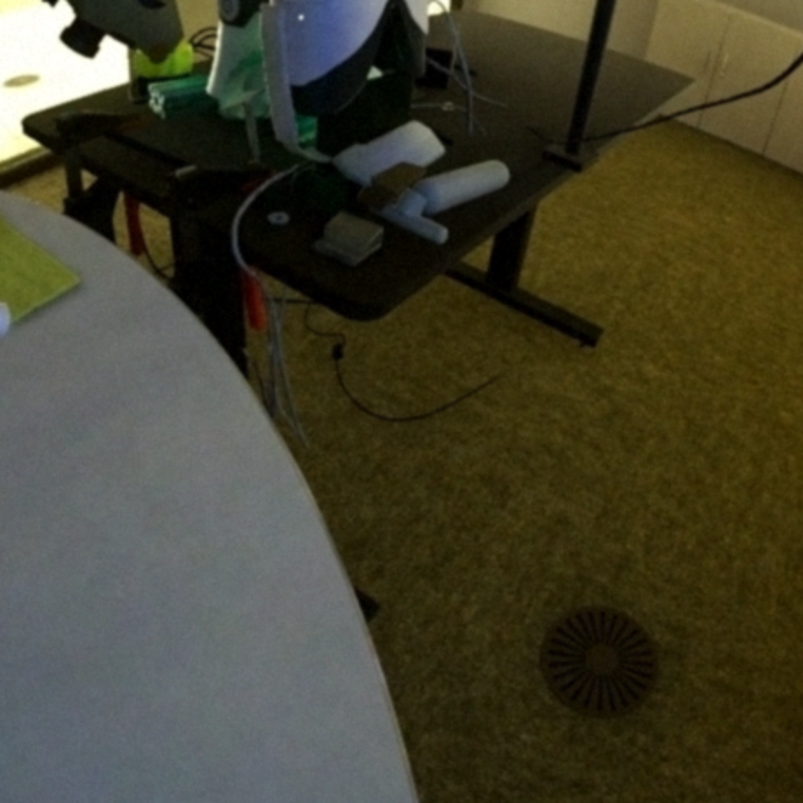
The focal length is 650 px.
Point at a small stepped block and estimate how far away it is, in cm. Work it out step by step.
Position in the image: (347, 239)
Edges: (324, 228), (375, 250)
Size in pixels = sqrt((375 - 324)**2 + (250 - 228)**2) = 56 px
Physical size ~ 4.8 cm
Distance = focal length * physical size / size in pixels = 650 * 4.8 / 56 = 55.7 cm
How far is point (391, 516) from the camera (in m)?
1.198
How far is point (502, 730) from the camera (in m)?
0.876
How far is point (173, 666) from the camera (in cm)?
27.0
